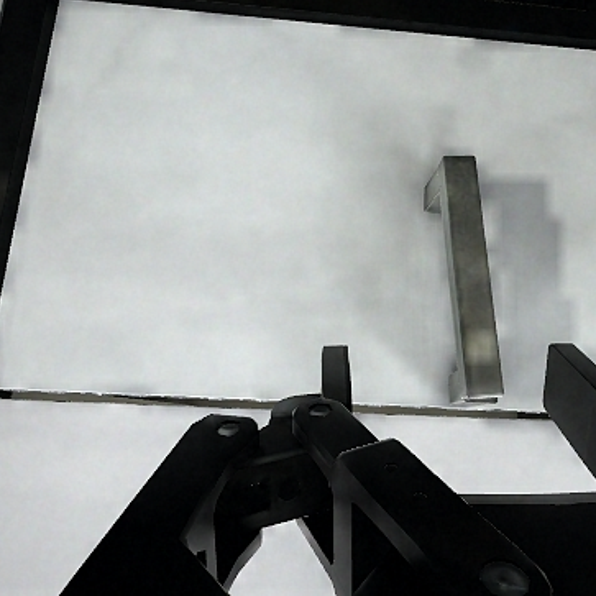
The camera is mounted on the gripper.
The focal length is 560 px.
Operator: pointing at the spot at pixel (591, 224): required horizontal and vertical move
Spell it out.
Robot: Eight centimetres to the right, three centimetres up
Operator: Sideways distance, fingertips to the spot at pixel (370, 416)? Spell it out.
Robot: Two centimetres to the left
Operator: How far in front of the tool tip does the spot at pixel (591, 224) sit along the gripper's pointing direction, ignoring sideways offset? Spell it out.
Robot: Seven centimetres
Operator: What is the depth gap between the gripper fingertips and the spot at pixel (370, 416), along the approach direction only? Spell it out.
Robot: Three centimetres
